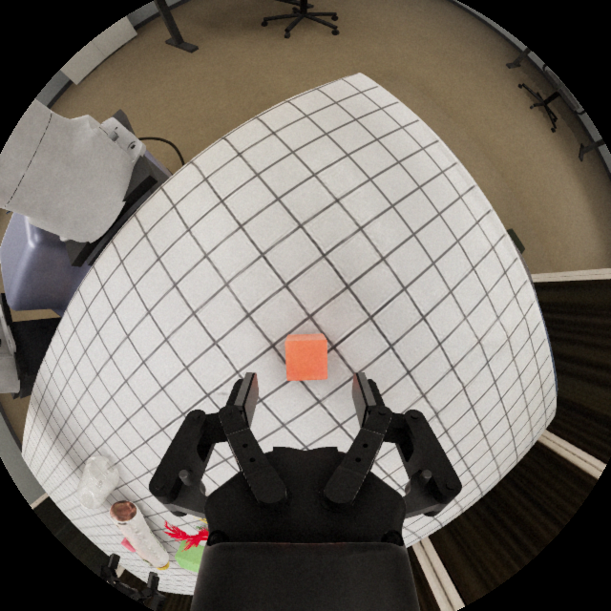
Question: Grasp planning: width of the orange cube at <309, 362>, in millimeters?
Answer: 35

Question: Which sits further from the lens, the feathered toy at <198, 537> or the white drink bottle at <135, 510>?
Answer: white drink bottle

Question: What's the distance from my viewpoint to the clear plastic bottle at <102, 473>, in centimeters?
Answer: 19.7

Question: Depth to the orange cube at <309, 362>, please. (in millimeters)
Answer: 194

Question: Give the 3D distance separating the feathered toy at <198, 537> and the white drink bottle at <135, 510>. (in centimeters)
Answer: 15.0

